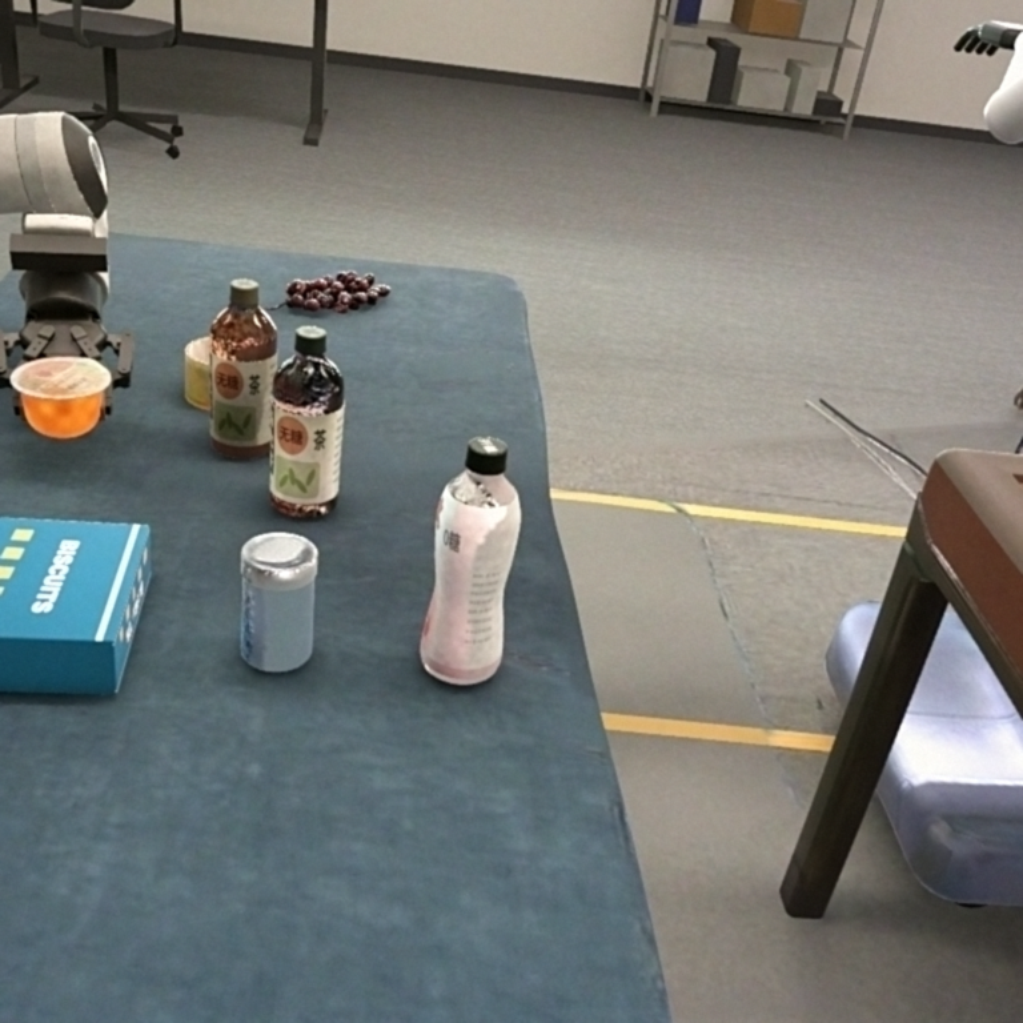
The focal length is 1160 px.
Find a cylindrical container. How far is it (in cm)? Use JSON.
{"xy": [280, 633], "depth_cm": 89.3}
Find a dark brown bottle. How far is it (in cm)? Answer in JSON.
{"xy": [311, 452], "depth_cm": 107.8}
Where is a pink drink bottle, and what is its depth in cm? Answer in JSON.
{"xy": [476, 561], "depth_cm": 86.5}
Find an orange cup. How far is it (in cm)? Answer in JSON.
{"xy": [47, 384], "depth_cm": 109.2}
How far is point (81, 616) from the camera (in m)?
0.862
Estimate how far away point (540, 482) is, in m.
1.241
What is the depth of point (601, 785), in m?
0.850
